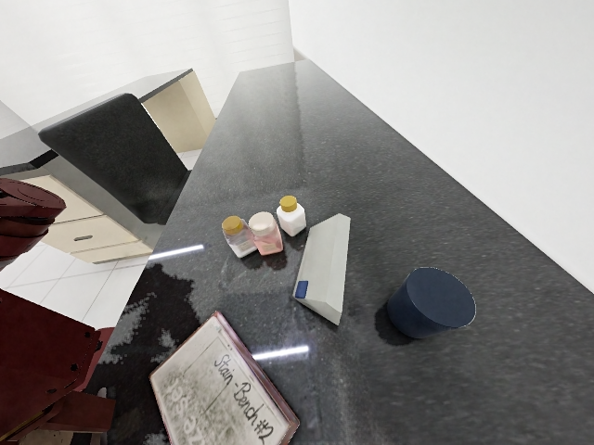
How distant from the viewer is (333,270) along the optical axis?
0.657 feet

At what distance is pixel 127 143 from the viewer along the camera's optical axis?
0.770m

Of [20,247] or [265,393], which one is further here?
[20,247]

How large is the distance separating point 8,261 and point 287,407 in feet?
1.424

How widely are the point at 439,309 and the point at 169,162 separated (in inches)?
50.38

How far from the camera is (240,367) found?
19.3cm

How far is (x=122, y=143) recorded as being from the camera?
75.0 cm

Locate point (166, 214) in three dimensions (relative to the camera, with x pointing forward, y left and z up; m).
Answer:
(0.889, 0.661, 0.040)

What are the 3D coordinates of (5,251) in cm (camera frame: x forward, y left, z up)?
(23.8, 39.6, -4.0)

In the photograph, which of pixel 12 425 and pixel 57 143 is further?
pixel 57 143

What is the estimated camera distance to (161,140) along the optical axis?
973 mm

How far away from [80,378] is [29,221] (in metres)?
0.278

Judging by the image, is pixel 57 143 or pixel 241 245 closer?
pixel 241 245

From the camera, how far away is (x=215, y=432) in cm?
16.5

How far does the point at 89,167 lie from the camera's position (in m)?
0.634

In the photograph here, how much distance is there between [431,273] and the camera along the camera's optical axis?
0.173 meters

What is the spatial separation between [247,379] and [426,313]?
190 millimetres

